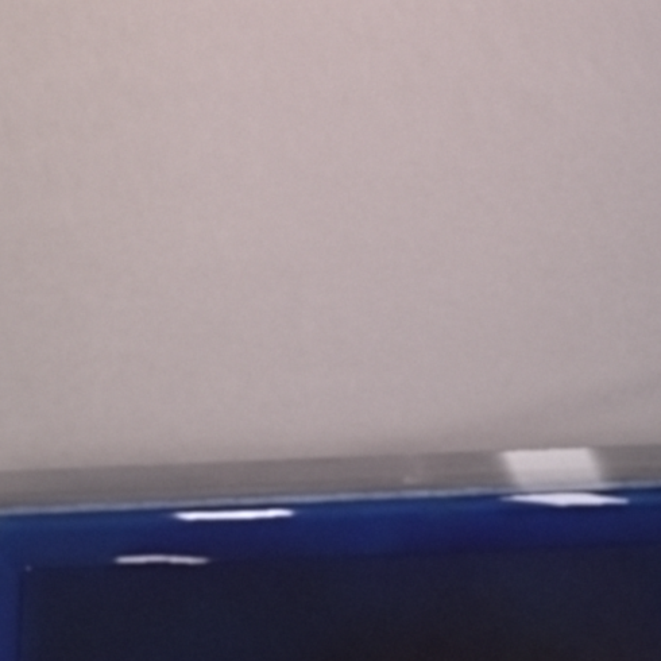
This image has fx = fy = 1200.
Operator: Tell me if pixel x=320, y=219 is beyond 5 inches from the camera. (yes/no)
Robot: yes
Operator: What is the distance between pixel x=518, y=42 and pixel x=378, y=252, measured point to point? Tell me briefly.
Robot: approx 2.3 inches
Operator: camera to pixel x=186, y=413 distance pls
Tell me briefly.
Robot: Roughly 7.7 inches from the viewpoint.
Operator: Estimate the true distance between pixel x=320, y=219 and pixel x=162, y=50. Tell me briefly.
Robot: Looks like 2.0 inches.
